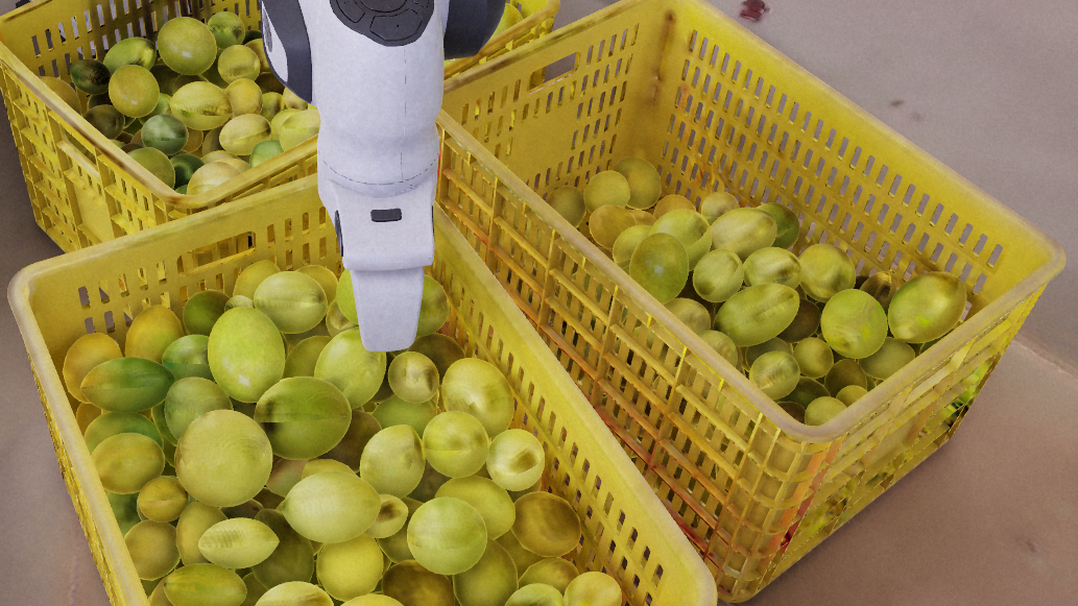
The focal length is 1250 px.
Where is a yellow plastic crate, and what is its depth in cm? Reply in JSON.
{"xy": [790, 497], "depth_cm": 98.1}
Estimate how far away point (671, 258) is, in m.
1.146
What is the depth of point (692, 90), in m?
1.347
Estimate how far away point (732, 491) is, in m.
1.001
